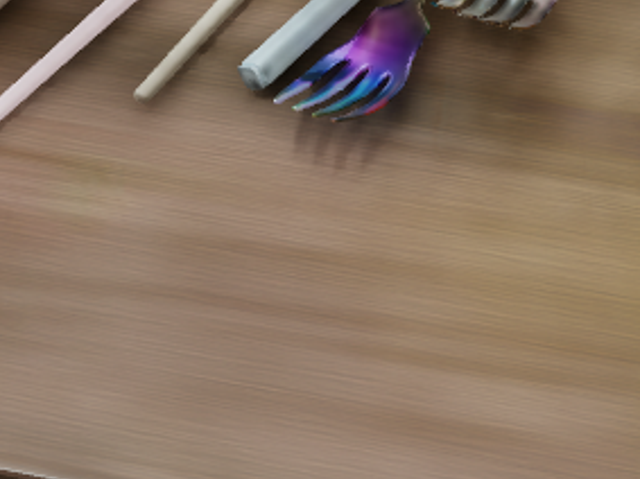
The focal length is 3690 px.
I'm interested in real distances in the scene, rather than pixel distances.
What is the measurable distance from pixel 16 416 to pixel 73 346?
2.5 centimetres

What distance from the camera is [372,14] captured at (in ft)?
3.191

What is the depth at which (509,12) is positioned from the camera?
0.966m

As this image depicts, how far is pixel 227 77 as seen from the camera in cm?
96.2

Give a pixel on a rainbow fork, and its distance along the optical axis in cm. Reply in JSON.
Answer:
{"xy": [378, 53], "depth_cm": 96.3}

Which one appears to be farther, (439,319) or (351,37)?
(351,37)

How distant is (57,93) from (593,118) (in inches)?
5.49

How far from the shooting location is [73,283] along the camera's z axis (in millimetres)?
914

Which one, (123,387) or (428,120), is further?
(428,120)

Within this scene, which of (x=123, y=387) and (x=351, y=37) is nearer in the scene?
(x=123, y=387)

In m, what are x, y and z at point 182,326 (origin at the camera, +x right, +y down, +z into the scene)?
(-0.034, 0.021, 0.904)

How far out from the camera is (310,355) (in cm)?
89.6

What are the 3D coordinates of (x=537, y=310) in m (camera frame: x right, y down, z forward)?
(0.053, 0.017, 0.903)

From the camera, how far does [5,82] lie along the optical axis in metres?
0.964

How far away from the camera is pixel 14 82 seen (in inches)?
37.94

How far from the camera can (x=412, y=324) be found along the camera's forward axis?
0.901m

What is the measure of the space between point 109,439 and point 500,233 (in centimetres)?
11.5

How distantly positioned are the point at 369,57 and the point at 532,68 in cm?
4.3
